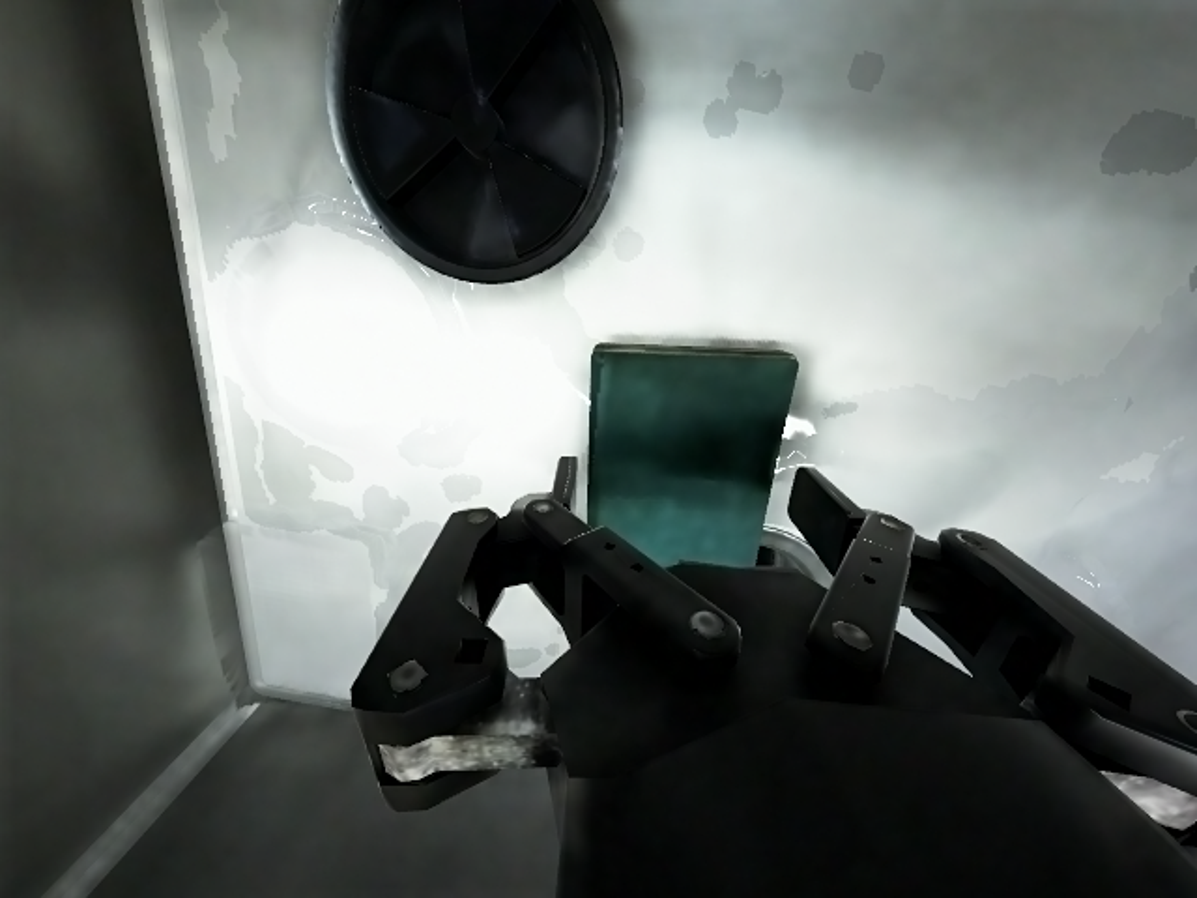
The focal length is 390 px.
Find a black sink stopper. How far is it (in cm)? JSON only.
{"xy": [485, 141], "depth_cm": 11.9}
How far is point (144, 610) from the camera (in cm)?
15.8
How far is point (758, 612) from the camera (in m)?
0.082
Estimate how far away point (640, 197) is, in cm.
13.5
